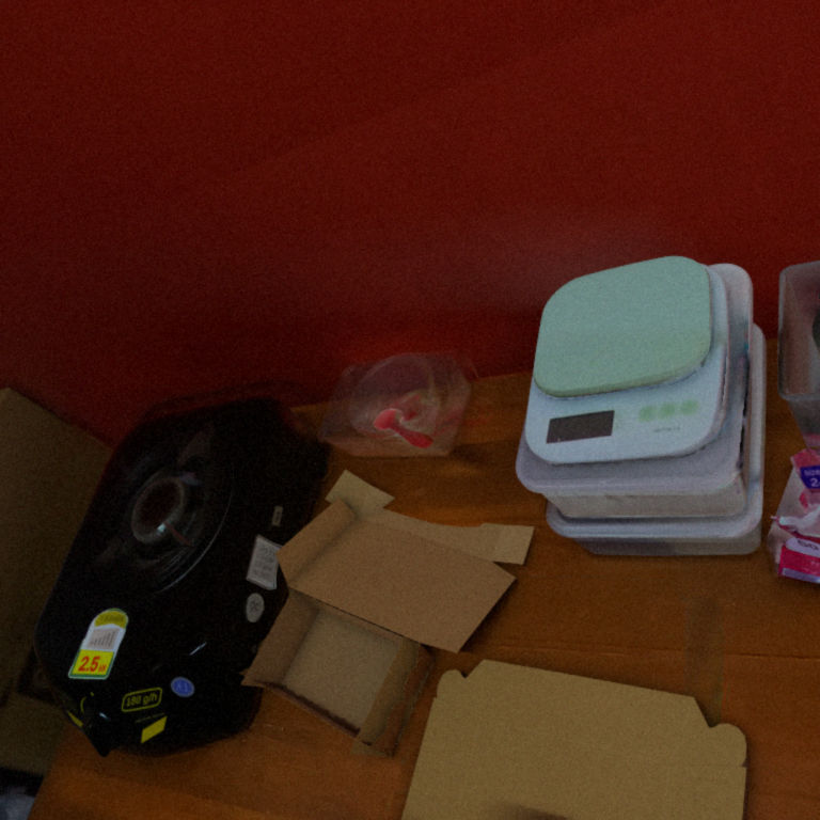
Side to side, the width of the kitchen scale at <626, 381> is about 15cm.
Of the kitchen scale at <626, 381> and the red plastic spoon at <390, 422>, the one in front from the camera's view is the kitchen scale.
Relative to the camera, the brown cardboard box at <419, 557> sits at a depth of 77cm.
